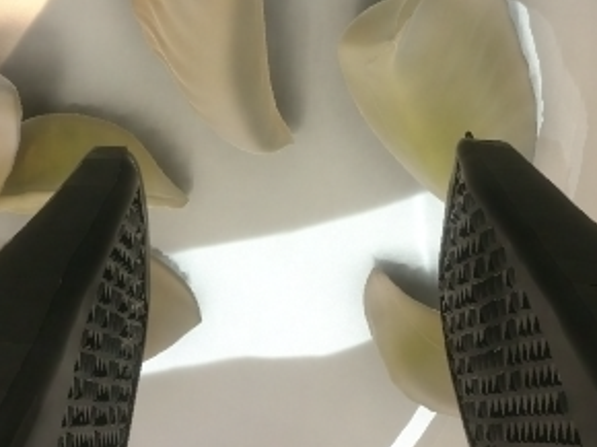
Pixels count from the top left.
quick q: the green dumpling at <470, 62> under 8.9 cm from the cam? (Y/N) N
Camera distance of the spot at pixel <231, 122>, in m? About 0.19 m
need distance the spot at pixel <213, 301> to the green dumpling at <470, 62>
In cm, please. About 9 cm
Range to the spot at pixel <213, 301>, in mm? About 249 mm
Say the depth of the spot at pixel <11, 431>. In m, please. About 0.07 m
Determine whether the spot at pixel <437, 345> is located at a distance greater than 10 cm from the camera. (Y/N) Y
